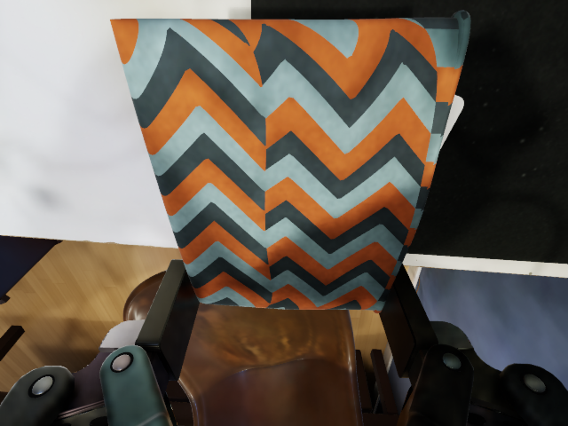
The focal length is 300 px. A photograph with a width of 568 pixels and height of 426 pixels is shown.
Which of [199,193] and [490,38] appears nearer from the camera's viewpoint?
[199,193]

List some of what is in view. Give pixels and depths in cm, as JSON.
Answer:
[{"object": "zigzag patterned pouch", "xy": [269, 179], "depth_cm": 8.4}]

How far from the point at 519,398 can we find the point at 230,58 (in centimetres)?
10.8

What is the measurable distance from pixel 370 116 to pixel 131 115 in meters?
0.15

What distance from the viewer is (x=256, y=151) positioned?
7.9 cm

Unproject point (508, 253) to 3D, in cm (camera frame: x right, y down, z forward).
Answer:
(16.7, 3.0, 22.1)

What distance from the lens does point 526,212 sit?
0.655 feet

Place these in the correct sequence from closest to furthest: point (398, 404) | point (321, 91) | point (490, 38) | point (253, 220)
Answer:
point (321, 91) < point (253, 220) < point (490, 38) < point (398, 404)

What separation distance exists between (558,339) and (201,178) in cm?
78.4

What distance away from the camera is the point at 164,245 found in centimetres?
22.7

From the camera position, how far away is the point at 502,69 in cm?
15.0

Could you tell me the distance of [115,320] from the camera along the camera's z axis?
1510 mm

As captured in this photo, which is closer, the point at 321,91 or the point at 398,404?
the point at 321,91

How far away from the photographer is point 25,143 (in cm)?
18.2

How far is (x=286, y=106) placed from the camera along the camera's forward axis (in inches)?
2.84

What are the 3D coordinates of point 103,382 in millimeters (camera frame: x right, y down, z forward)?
(-47, 44, 77)

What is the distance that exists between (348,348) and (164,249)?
2.767 ft

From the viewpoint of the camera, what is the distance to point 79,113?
170 mm
